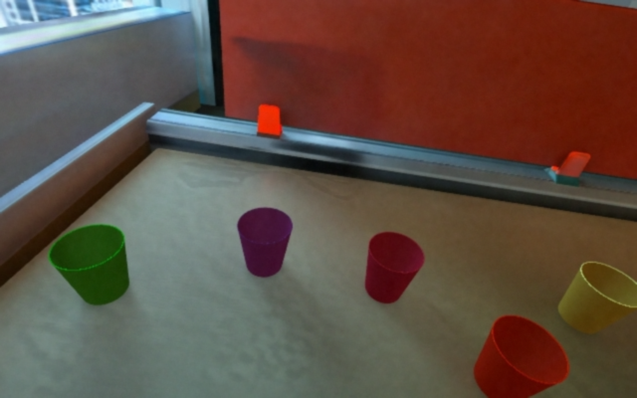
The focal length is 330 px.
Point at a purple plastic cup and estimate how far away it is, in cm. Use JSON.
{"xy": [269, 229], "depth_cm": 52.3}
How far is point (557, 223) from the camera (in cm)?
70.8
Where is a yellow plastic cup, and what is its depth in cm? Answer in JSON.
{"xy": [594, 305], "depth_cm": 45.2}
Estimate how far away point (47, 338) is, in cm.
39.1
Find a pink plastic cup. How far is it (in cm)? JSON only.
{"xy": [395, 250], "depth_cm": 50.5}
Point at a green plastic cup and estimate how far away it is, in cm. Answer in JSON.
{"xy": [79, 255], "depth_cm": 43.6}
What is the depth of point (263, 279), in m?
0.498
